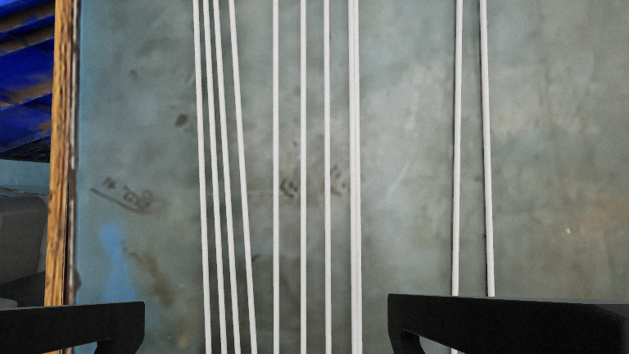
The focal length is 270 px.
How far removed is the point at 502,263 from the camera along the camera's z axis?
12.2 centimetres

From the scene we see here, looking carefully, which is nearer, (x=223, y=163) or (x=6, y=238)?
(x=223, y=163)

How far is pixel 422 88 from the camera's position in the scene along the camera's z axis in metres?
0.125

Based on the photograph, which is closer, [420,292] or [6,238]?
[420,292]

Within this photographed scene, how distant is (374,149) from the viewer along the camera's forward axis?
12.4cm

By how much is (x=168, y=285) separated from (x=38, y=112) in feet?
2.288

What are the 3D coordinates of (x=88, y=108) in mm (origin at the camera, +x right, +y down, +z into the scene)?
(-106, -32, 126)

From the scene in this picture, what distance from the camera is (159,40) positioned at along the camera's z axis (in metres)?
0.127

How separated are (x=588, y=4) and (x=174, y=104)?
19.9 cm

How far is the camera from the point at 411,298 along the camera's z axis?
7.5 centimetres

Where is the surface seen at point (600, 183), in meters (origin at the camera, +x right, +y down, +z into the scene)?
(0.131, 0.003, 0.123)

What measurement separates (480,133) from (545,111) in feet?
0.104

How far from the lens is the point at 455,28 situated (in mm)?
126

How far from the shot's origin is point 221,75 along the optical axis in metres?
0.123

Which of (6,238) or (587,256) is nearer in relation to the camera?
(587,256)

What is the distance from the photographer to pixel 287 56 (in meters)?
0.126
